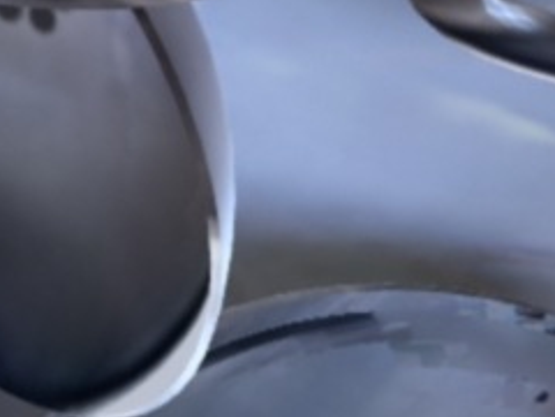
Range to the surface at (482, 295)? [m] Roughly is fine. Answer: 0.31 meters.
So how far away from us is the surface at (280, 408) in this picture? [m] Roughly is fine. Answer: 0.26 meters.
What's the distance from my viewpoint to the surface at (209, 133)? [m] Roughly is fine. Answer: 0.12 meters.
